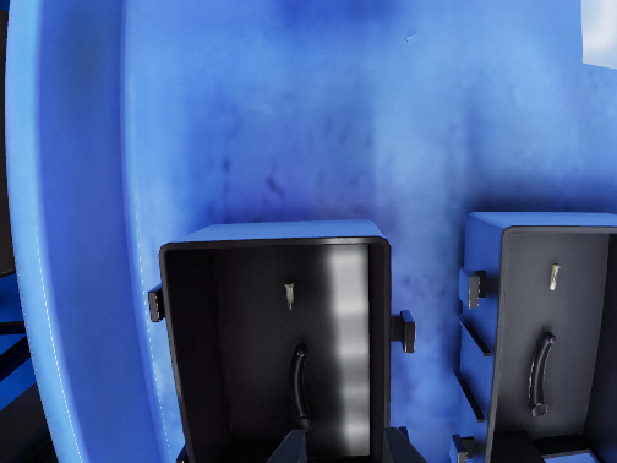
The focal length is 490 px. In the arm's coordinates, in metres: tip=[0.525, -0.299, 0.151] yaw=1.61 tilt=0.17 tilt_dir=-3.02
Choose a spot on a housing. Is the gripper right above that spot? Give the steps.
Housing: pixel (509, 274)
Spot straight below the gripper: (344, 311)
Gap right in the picture ≈ 0.076 m
Gap up in the picture ≈ 0.015 m
Picture right, in the arm's axes = (cos(yaw), sin(yaw)) = (cos(1.61), sin(1.61)) = (-0.039, 0.999)
Picture up, in the arm's axes = (-sin(yaw), cos(yaw)) = (-0.999, -0.039)
Move = gap right × picture right + gap up × picture up = 0.076 × (-0.039, 0.999) + 0.015 × (-0.999, -0.039) = (-0.018, 0.075) m
New position = tip + move = (0.525, -0.299) + (-0.018, 0.075) = (0.507, -0.224) m
Length of the move = √((-0.018)² + 0.075²) = 0.077 m
Lined up (within 0.02 m)? 0.077 ≥ 0.02, so no
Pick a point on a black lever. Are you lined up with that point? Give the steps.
Black lever: pixel (535, 403)
Spot straight below the gripper: (344, 311)
Gap right in the picture ≈ 0.093 m
Gap up in the picture ≈ -0.049 m
Picture right, in the arm's axes = (cos(yaw), sin(yaw)) = (cos(1.61), sin(1.61)) = (-0.039, 0.999)
Picture up, in the arm's axes = (-sin(yaw), cos(yaw)) = (-0.999, -0.039)
Move = gap right × picture right + gap up × picture up = 0.093 × (-0.039, 0.999) + (-0.049) × (-0.999, -0.039) = (0.045, 0.095) m
New position = tip + move = (0.525, -0.299) + (0.045, 0.095) = (0.570, -0.204) m
Length of the move = √(0.045² + 0.095²) = 0.105 m
Lined up (within 0.02 m)? 0.105 ≥ 0.02, so no
